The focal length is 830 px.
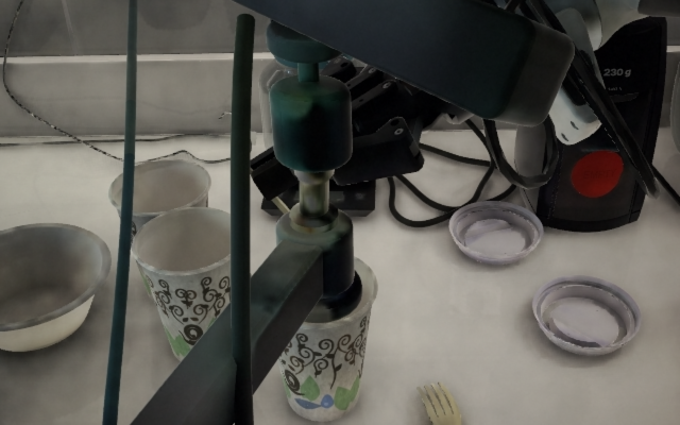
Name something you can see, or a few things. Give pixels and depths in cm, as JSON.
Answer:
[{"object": "fork", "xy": [444, 420], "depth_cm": 63.1}, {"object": "white lid", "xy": [584, 305], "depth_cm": 75.0}, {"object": "blue cable", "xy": [120, 290], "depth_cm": 55.7}, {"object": "black power cord", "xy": [451, 209], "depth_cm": 87.0}]

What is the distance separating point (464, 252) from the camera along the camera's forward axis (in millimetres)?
817

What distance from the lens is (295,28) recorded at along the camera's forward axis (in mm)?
284

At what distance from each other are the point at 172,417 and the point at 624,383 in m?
0.519

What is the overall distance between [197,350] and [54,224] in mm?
562

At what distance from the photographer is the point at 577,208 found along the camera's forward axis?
0.823 m

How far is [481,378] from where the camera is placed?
0.682 meters

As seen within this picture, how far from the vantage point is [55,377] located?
0.696 metres

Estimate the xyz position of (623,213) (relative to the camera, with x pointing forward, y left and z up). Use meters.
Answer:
(0.835, -0.286, -0.001)

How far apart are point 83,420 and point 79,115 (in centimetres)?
47.4

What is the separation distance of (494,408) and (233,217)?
0.451 metres

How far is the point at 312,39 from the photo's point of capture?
29.1 cm

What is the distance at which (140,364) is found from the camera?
705 millimetres

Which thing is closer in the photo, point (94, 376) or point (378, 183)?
point (94, 376)

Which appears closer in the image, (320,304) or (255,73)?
(320,304)

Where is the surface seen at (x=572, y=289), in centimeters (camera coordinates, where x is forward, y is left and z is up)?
(75.7, -21.3, -7.1)

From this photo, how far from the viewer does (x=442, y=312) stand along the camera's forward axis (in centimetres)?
74.9

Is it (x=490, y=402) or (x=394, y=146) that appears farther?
(x=490, y=402)
